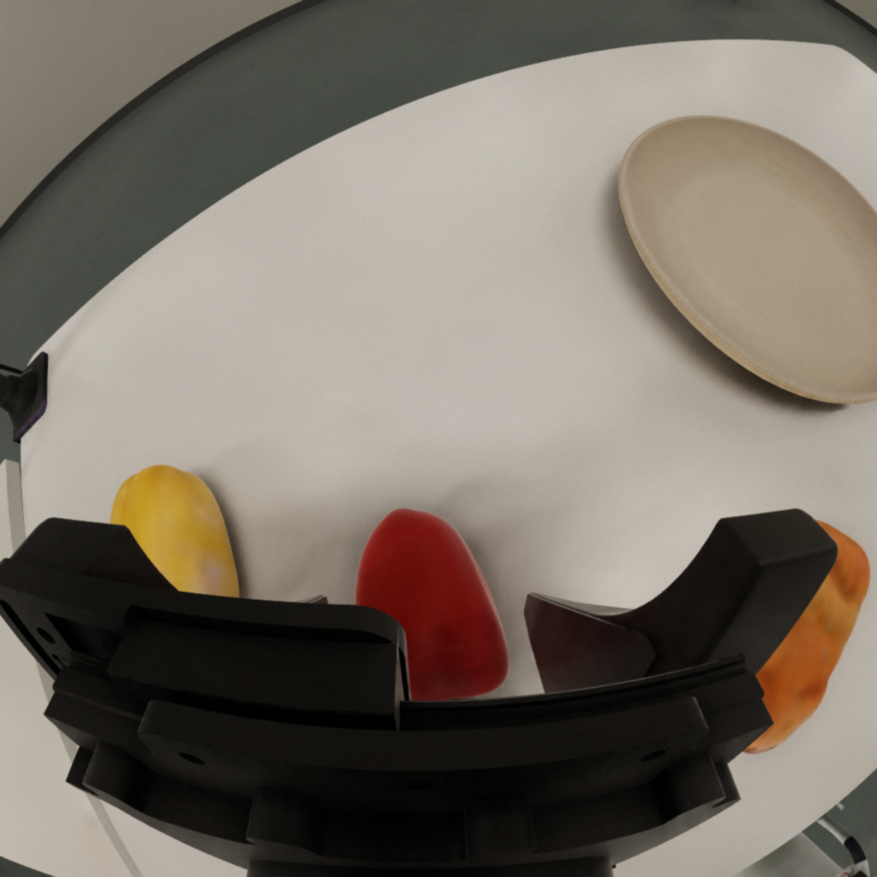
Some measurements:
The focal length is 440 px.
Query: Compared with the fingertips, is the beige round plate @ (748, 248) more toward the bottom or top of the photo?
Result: Top.
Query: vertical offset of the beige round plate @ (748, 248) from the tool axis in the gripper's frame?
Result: Up 13.3cm.
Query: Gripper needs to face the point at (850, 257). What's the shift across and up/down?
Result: Right 29.4cm / up 14.9cm.
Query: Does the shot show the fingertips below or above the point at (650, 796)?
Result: Above.
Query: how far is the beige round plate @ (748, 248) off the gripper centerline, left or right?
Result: Right 19.9cm.
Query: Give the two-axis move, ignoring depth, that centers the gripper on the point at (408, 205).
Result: Left 1.0cm / up 14.0cm.
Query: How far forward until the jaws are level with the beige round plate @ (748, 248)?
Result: Approximately 12.4cm.
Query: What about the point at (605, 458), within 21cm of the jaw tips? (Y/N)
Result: Y.
